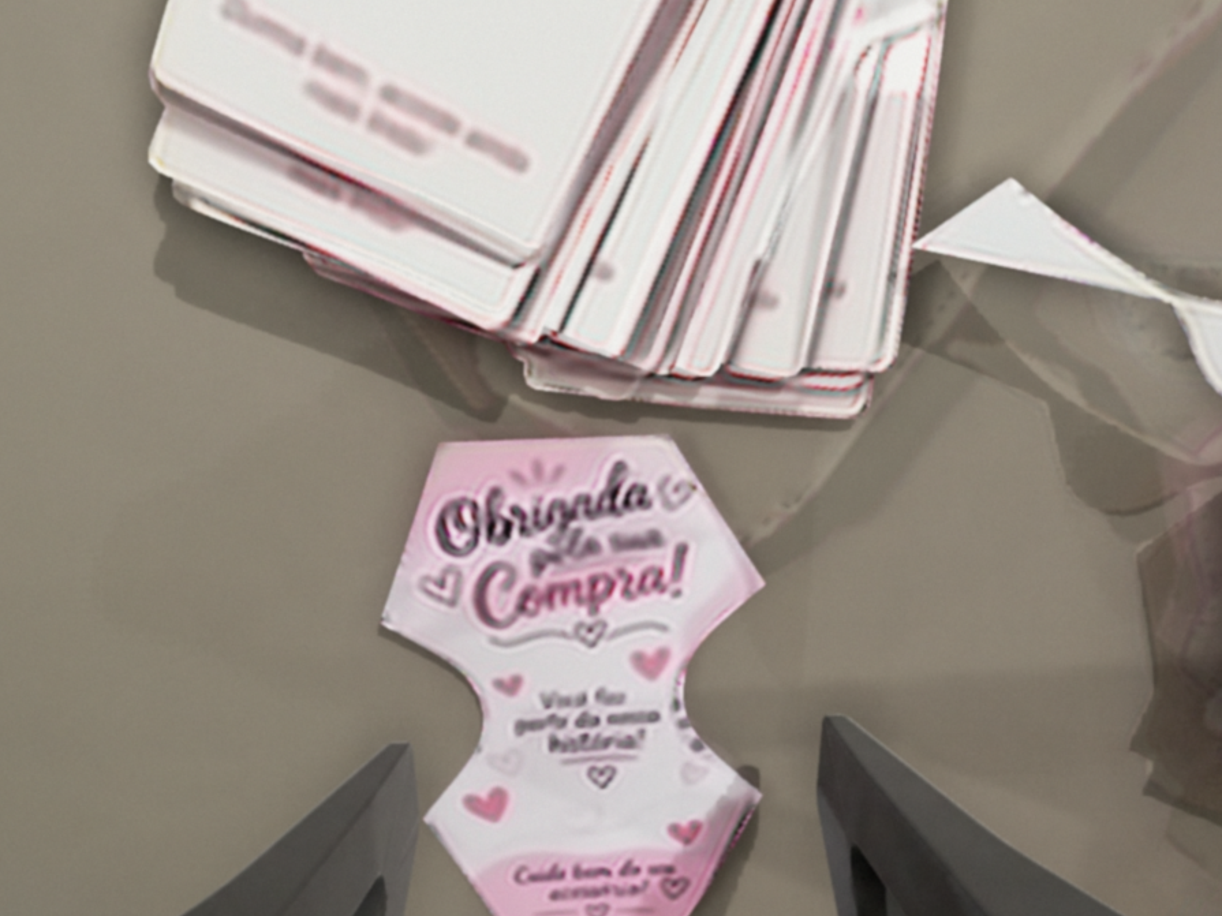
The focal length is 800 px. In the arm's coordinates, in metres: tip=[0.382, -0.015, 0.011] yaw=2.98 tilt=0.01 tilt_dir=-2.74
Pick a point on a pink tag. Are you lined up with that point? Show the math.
Pink tag: at (591, 819)
Spot straight below the gripper: (617, 717)
Error right in the picture: about -0.004 m
Error up in the picture: about -0.019 m
Picture right, in the arm's axes = (cos(yaw), sin(yaw)) = (cos(2.98), sin(2.98)) = (-0.987, 0.161)
Picture up, in the arm's axes = (-sin(yaw), cos(yaw)) = (-0.161, -0.987)
Move = error right * picture right + error up * picture up = -0.004 * (-0.987, 0.161) + (-0.019) * (-0.161, -0.987) = (0.007, 0.018) m
Target = tip + move = (0.382, -0.015) + (0.007, 0.018) = (0.389, 0.003) m
Length of the move = sqrt(0.007^2 + 0.018^2) = 0.019 m
Lined up (within 0.02 m)? 0.019 < 0.02, so yes
